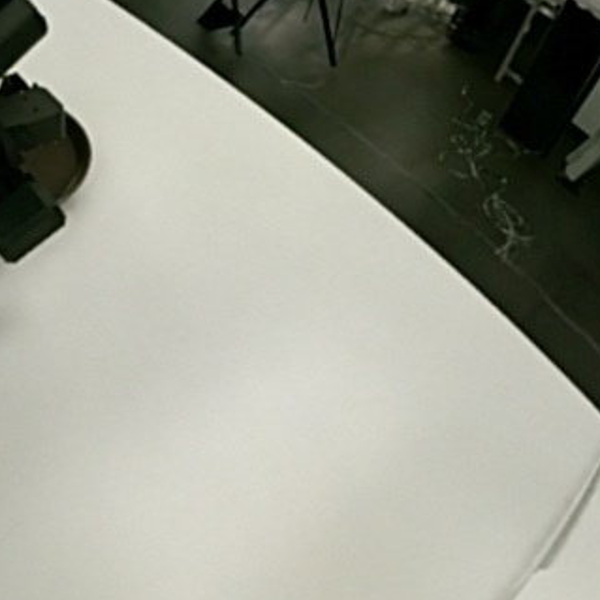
Operator: How far does the camera sit from the point at (79,215)?
(A) 559 mm (B) 396 mm
Robot: A
Operator: How far does the camera sit from the point at (277,213)?
(A) 457 mm (B) 667 mm (C) 313 mm
Robot: B
Operator: How far does the camera sit from the point at (405,377)?
(A) 568 mm (B) 890 mm
Robot: A
Operator: How far does the camera sit from the point at (53,523)?
(A) 515 mm (B) 739 mm (C) 359 mm
Robot: C
Operator: How far does the camera sit from the point at (76,525)?
(A) 364 mm (B) 900 mm (C) 573 mm
Robot: A
